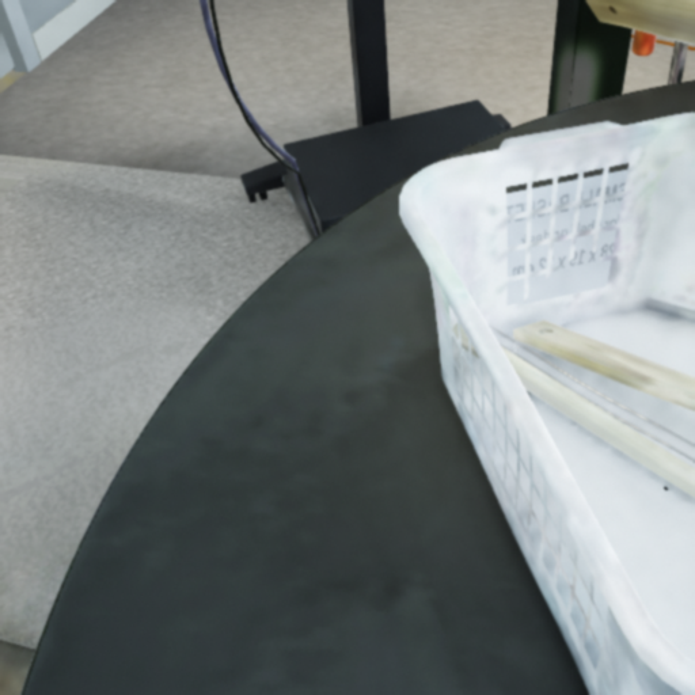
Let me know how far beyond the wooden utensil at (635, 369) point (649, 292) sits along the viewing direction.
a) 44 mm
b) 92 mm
b)
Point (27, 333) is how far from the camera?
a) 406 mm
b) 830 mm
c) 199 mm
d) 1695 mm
d)
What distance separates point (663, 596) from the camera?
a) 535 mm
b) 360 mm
b)
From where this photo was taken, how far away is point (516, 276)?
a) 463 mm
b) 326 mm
a)
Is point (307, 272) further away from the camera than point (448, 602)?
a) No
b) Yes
b)
